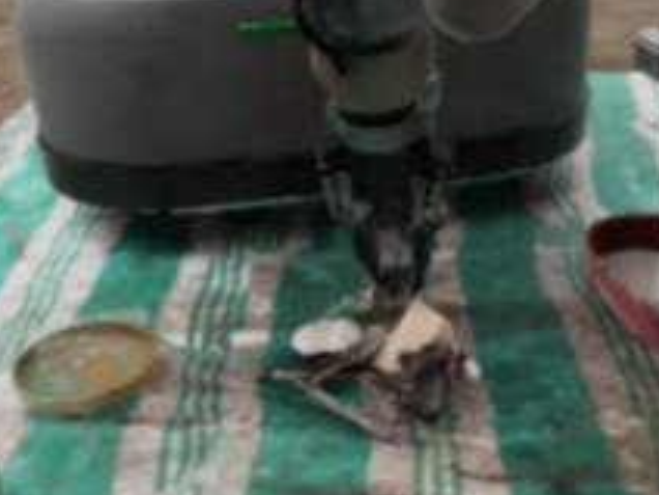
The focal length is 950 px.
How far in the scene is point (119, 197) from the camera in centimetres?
91.0

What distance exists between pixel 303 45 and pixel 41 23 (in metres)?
0.233

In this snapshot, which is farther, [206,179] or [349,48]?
[206,179]

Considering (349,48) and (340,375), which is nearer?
(349,48)

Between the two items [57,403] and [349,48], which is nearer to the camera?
[349,48]

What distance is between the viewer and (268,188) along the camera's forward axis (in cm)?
90.7

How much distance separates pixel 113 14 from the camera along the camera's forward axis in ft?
2.760

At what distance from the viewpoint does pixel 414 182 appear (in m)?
0.618

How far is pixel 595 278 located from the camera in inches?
31.83

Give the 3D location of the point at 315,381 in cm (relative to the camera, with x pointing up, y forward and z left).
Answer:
(-10.2, 72.2, 1.0)

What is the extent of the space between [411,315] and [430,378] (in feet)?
0.263

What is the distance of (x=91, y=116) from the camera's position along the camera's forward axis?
0.885m

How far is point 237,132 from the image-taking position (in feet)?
2.895

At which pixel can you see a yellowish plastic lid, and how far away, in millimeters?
(76,375), 769 millimeters

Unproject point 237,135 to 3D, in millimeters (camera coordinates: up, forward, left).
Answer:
(102, 884, 82)

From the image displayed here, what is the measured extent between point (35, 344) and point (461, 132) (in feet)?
1.397

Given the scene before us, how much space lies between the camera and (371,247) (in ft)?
2.233

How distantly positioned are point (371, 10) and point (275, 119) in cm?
37.9
